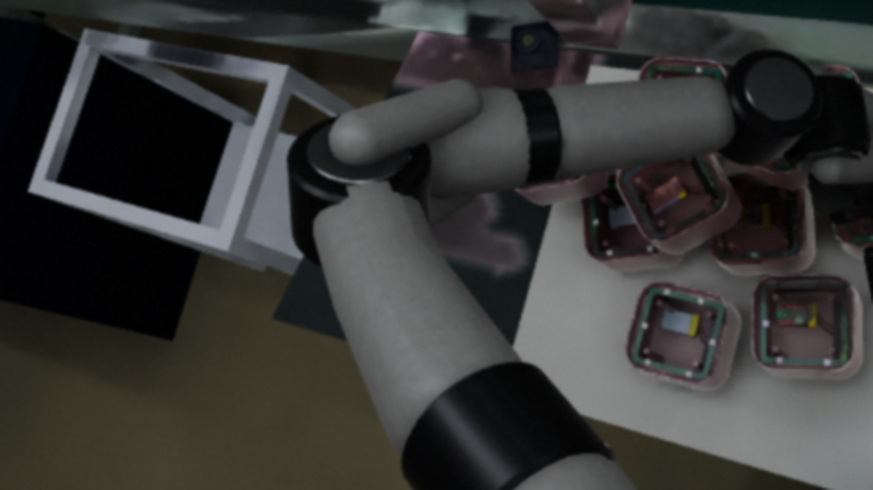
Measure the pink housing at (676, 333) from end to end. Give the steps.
Real size ~ 9.2 cm
Opposite edges: (631, 322), (734, 348)
Apparent size = sqrt((734 - 631)**2 + (348 - 322)**2) = 106 px
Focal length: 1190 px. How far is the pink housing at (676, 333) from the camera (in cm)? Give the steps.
Depth = focal length * real size / apparent size = 1190 * 9.2 / 106 = 103.3 cm
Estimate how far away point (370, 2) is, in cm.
138.3
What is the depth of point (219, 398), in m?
2.24
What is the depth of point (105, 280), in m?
2.14
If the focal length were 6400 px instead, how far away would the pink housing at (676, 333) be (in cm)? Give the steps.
Depth = focal length * real size / apparent size = 6400 * 9.2 / 106 = 555.5 cm
